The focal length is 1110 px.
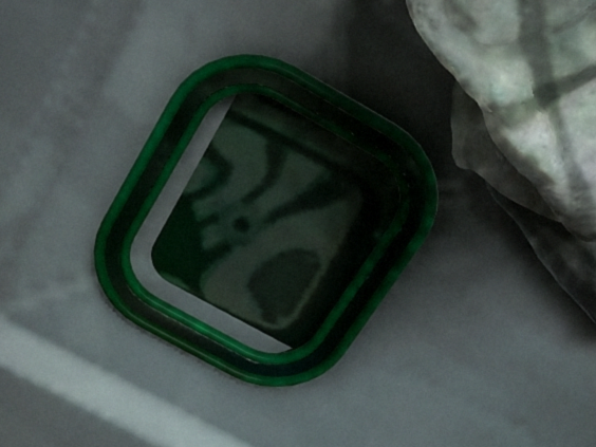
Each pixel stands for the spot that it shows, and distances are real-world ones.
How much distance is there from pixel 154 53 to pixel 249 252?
6.2cm

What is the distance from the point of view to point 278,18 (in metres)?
0.281

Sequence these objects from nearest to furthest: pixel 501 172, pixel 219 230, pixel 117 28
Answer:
pixel 501 172 < pixel 117 28 < pixel 219 230

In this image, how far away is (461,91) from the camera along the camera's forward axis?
0.899 feet

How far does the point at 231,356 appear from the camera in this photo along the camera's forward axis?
12.66 inches

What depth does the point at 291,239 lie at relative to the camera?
30.7cm

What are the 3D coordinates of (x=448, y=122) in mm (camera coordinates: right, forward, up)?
(40, 293, 27)

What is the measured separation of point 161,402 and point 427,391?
0.078 m

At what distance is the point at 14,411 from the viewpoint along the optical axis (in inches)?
12.85

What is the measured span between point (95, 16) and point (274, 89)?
4.8 centimetres

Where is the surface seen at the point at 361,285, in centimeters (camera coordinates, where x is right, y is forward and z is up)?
(1.8, 30.7, -1.7)

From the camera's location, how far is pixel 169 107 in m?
0.289

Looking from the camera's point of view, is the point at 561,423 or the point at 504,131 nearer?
the point at 504,131

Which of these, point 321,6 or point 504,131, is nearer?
point 504,131

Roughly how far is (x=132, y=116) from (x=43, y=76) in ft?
0.084

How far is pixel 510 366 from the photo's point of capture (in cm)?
32.1

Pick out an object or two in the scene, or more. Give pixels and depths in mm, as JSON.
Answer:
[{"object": "small green square", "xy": [297, 229], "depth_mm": 306}]

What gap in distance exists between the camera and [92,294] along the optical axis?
1.046 feet
